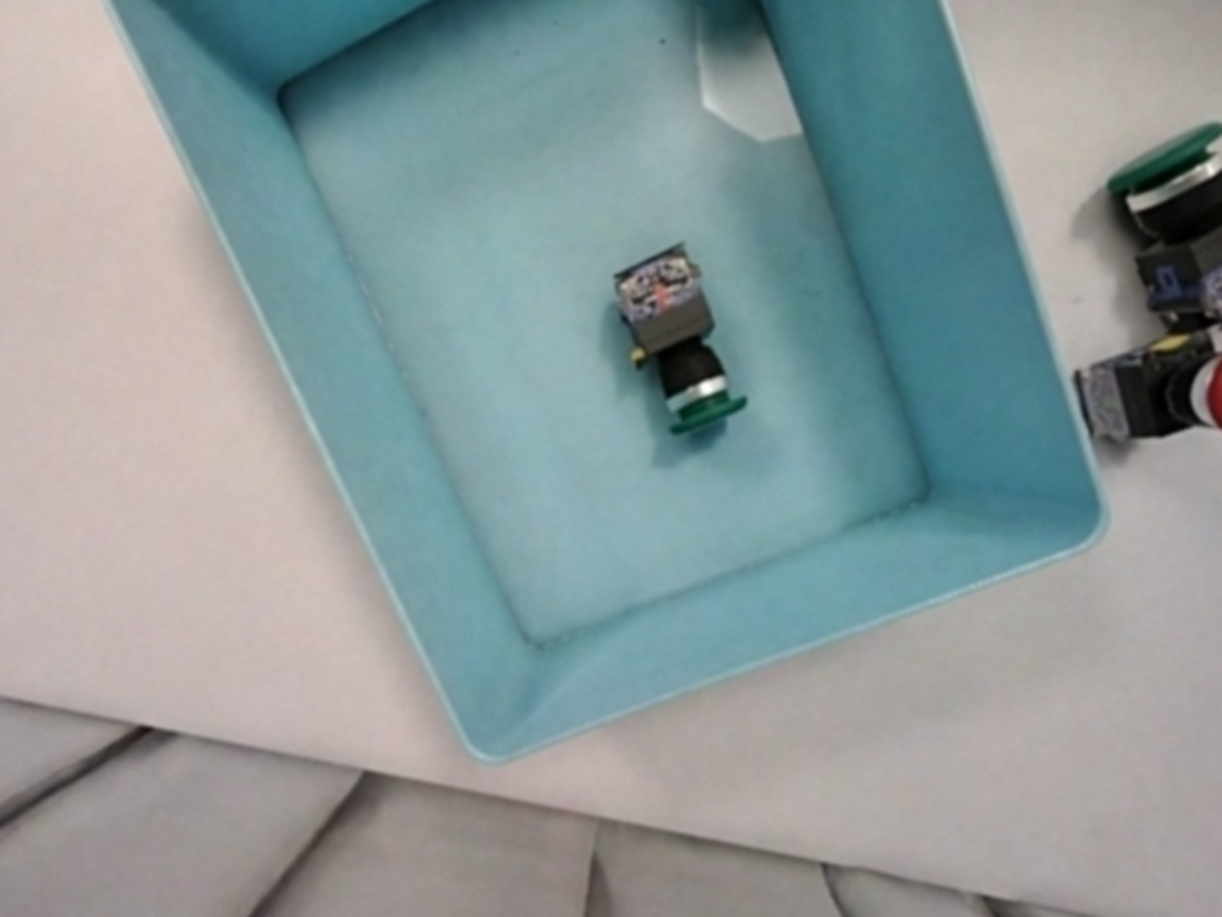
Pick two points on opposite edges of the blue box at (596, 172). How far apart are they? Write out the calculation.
Physical span ≈ 24.6 cm
Edge pixels: (247, 300), (961, 39)
Span in pixels = √((961 - 247)² + (300 - 39)²) = 760 px
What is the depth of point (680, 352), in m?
0.276
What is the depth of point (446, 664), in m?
0.242
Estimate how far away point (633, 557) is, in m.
0.320
